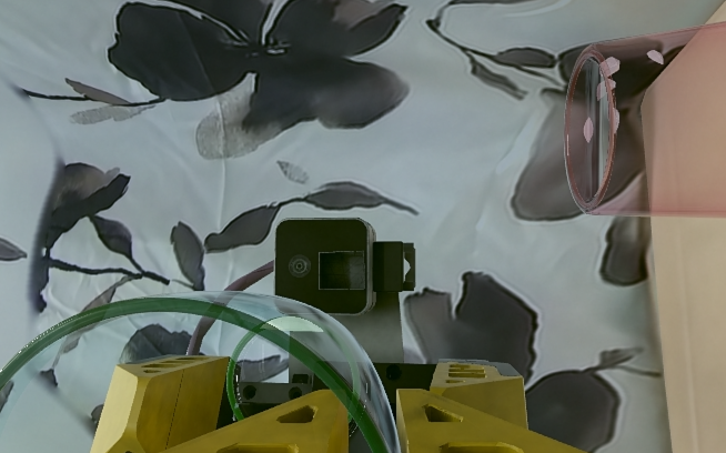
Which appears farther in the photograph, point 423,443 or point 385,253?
point 385,253

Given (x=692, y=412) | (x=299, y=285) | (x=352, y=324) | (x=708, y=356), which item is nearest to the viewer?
(x=299, y=285)

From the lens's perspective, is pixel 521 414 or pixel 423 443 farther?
pixel 521 414

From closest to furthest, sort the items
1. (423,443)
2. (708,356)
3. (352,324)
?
(423,443)
(352,324)
(708,356)

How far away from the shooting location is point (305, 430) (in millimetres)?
74

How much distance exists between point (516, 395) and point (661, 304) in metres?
0.402

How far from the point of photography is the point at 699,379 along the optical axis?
401 mm

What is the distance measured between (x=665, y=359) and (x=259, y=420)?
0.489 metres

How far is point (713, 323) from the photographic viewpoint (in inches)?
14.97

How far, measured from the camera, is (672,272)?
1.455 ft

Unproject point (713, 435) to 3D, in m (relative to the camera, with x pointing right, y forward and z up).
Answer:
(0.266, 0.384, -0.159)

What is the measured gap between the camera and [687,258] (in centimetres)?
41.6

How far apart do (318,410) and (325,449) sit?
1.2 cm

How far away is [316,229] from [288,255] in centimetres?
1.7

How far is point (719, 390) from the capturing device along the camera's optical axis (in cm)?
37.3

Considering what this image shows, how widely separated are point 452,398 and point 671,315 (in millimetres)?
411

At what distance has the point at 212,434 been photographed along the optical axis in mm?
73

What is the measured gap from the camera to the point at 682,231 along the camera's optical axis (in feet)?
1.391

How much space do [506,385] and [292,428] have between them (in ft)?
0.265

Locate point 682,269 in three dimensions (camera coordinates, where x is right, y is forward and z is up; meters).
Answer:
(0.266, 0.425, -0.036)

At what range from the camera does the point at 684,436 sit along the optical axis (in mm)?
429

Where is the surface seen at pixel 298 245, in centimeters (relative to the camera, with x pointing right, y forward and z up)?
(-2.8, 21.5, -0.8)

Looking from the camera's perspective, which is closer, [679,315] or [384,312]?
[384,312]
